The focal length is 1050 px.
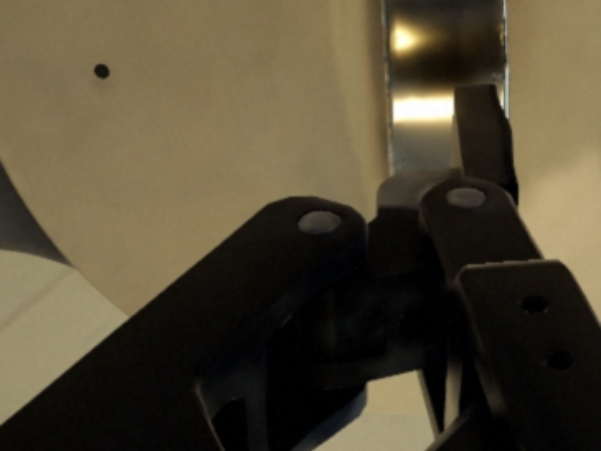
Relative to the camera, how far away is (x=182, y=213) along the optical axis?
0.801ft

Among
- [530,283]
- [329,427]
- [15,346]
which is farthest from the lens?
[15,346]

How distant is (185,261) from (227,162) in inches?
1.14

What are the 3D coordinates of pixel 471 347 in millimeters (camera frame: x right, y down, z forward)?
(17, 12, 102)

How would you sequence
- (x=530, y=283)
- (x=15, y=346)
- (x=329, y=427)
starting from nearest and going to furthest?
(x=530, y=283) < (x=329, y=427) < (x=15, y=346)

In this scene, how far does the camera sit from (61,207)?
24.6 centimetres

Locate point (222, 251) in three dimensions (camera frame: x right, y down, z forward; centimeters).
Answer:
(-0.9, 0.3, 11.9)

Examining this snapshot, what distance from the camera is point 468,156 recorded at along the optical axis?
0.143 metres

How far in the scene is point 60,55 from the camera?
0.227 meters

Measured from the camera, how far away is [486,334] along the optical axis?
0.097 meters

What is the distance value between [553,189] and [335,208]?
0.121m

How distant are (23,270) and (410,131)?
24.4cm

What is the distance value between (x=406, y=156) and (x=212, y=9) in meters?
0.052

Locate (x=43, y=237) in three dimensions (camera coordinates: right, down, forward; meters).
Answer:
(-0.063, 0.003, 0.265)

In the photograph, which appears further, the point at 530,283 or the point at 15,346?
the point at 15,346

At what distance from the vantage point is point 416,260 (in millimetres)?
126

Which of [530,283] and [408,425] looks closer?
[530,283]

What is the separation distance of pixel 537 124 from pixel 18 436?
0.159 m

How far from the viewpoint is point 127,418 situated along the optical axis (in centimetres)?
9.5

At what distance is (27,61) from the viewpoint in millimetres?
228

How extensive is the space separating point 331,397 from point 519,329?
1.61 inches

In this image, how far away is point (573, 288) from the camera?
10.2 centimetres
